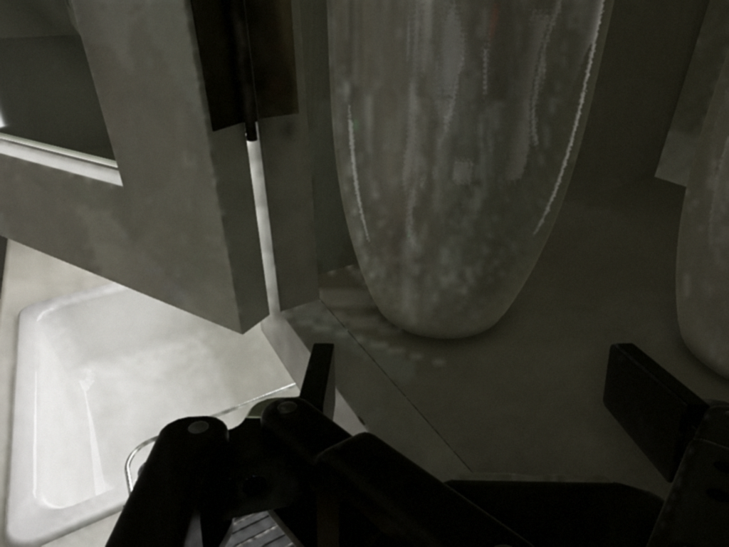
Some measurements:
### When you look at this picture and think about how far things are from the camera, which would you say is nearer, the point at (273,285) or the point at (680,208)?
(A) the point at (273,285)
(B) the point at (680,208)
(A) the point at (273,285)

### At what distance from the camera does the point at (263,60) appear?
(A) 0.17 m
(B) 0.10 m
(A) 0.17 m

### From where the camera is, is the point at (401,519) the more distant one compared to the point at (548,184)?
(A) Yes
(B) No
(B) No

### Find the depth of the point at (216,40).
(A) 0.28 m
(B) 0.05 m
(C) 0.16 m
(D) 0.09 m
(C) 0.16 m

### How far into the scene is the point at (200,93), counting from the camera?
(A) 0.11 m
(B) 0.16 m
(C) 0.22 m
(B) 0.16 m

